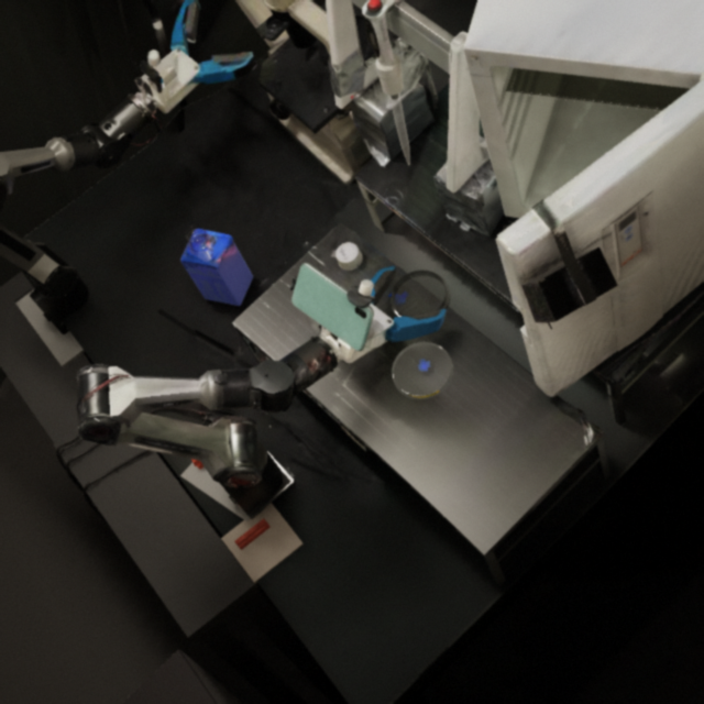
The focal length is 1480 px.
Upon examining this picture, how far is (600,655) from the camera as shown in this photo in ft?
9.555

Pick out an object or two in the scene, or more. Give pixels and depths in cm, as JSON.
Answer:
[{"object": "white pipette", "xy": [375, 25], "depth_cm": 214.0}, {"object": "white bottle cap", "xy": [350, 262], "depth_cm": 237.9}, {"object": "clear petri dish", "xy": [414, 371], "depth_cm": 227.3}]

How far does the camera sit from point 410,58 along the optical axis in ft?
7.934

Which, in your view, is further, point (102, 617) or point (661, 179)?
point (102, 617)

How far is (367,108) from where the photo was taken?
7.870ft

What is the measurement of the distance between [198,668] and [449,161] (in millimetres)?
918

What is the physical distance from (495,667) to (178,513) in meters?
0.842

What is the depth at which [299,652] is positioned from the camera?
8.772ft

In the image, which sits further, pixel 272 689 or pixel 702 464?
pixel 702 464

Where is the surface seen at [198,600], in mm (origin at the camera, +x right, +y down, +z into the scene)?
(-246, 398, 2370)

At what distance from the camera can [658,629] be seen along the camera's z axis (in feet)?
9.541

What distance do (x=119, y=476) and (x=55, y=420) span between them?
198mm

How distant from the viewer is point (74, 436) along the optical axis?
256.8 cm

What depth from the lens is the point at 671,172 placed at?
188.7 centimetres

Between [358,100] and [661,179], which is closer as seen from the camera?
[661,179]

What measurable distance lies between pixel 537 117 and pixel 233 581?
87.4 centimetres

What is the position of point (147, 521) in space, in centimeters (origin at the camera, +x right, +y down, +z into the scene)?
(-33.9, 28.2, 245.7)

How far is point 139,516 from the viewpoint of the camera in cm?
246.5
